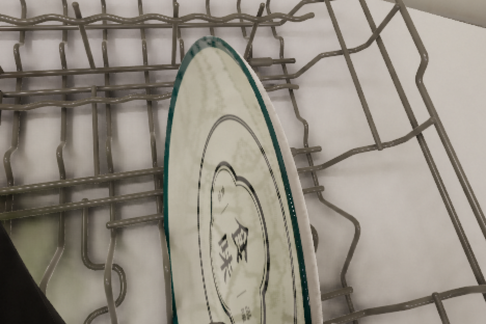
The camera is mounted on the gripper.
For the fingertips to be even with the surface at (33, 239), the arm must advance 10.4 centimetres.
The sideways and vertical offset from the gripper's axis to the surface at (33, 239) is 14.7 centimetres left and 5.2 centimetres down.
